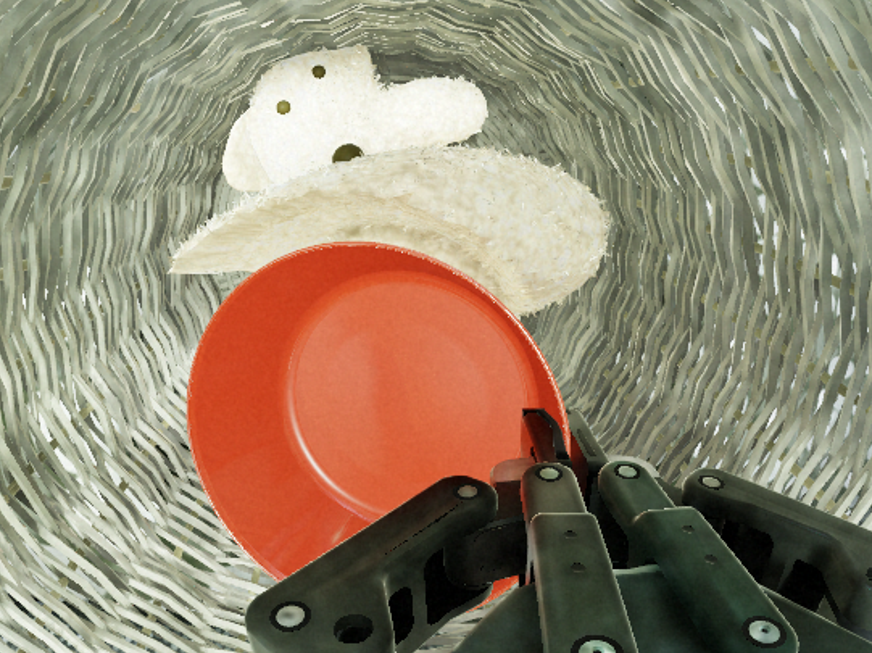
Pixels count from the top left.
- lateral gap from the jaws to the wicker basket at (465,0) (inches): left 0.9
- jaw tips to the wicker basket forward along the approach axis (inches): 1.6
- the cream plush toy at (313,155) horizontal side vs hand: left
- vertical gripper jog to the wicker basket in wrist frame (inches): up 5.3
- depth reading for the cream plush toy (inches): 7.9
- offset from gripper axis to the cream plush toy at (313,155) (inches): left 3.1 / up 3.3
